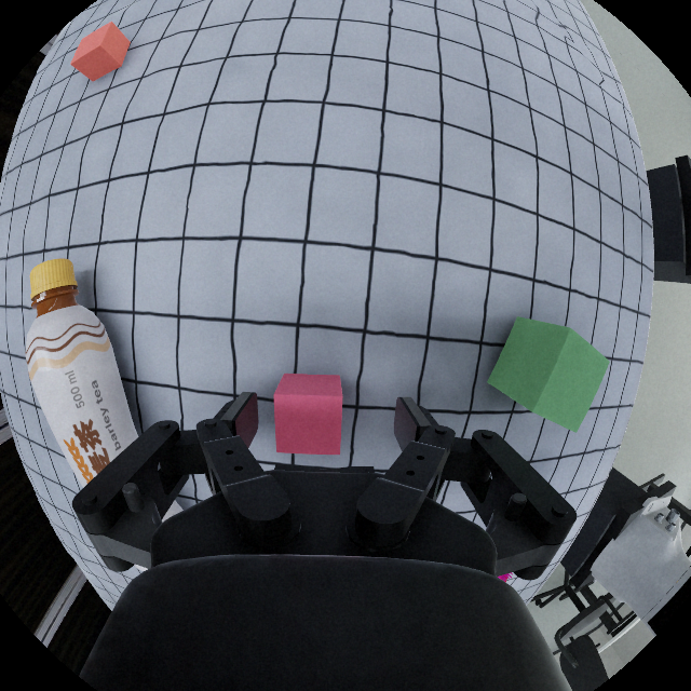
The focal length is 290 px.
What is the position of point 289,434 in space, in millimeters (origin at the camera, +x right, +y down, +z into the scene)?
(-28, 45, 142)

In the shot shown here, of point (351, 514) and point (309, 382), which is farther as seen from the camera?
point (309, 382)

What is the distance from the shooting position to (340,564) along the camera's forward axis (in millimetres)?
25

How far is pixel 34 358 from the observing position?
9.7 cm

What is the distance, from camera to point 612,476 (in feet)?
1.10

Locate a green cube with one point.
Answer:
[549, 389]

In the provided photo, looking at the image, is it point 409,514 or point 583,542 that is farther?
point 583,542

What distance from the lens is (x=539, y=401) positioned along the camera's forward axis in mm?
129

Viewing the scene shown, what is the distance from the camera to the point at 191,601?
1.8cm

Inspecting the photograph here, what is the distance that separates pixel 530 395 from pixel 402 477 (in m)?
0.11

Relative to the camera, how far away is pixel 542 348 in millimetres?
139

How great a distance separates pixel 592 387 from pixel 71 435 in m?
0.30

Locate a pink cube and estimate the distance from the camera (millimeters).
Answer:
[302,416], 140 millimeters

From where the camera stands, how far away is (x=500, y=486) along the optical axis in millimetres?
78

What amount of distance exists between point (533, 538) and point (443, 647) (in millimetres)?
64

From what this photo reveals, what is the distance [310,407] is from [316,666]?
12.8 centimetres

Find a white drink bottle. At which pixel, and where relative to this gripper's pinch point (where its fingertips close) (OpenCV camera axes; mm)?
(73, 364), offset (-139, -24, -40)

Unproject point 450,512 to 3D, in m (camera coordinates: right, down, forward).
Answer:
(0.027, 0.043, 0.064)

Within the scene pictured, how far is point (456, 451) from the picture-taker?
0.10 meters

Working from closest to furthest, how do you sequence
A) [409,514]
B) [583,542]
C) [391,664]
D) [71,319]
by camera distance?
[391,664]
[409,514]
[71,319]
[583,542]
